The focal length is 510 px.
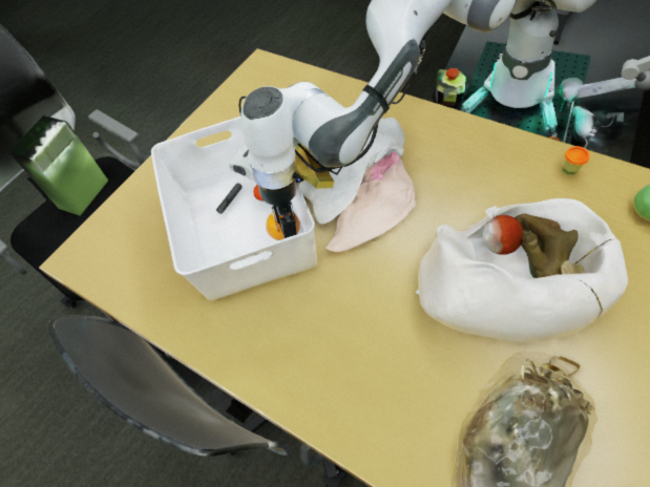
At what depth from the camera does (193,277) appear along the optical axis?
99.7 cm

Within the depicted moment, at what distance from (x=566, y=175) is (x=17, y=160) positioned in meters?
1.552

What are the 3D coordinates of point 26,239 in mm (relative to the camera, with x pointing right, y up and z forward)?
(-1019, 12, 1723)

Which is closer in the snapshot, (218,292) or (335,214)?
(218,292)

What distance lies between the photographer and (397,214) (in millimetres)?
1183

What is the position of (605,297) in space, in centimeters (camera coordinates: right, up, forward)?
(49.7, -9.6, 92.8)

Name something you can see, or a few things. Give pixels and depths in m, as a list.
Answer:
- chair (207, 431): 0.913 m
- green box (57, 148): 1.579 m
- white bag (510, 295): 0.918 m

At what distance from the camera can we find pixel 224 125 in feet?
3.936

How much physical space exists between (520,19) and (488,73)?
320mm

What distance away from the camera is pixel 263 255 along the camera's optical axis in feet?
3.848

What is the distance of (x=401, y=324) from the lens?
3.430ft

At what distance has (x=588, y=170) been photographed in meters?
1.211

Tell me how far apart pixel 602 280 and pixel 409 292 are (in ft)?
1.163

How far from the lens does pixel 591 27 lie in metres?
1.650

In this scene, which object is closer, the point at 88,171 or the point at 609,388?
the point at 609,388

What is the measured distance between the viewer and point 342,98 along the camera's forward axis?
4.726ft

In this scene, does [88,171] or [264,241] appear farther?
[88,171]

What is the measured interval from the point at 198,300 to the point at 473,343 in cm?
58.2
